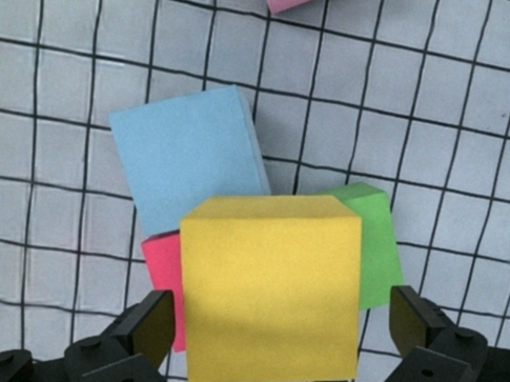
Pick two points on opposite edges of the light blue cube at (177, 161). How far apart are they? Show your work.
Real span ≈ 7.7 cm
Edges: (125, 175), (257, 141)
Span in pixels = √((257 − 125)² + (175 − 141)²) = 136 px
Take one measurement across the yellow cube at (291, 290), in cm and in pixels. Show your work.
Real span ≈ 7.0 cm
Edges: (182, 290), (359, 290)
Span in pixels = 359 − 182 = 177 px
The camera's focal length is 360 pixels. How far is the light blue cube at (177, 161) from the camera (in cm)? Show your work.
Distance = focal length × real span / span in pixels = 360 × 7.7 / 136 = 20.4 cm
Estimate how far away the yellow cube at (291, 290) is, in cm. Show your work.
Distance = focal length × real span / span in pixels = 360 × 7.0 / 177 = 14.2 cm
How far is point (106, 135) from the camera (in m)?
0.26
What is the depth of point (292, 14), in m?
0.26
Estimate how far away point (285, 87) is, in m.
0.26
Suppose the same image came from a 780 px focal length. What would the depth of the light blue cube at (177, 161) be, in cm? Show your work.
Distance = focal length × real span / span in pixels = 780 × 7.7 / 136 = 44.2 cm
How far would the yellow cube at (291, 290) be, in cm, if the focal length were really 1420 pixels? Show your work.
Distance = focal length × real span / span in pixels = 1420 × 7.0 / 177 = 56.2 cm
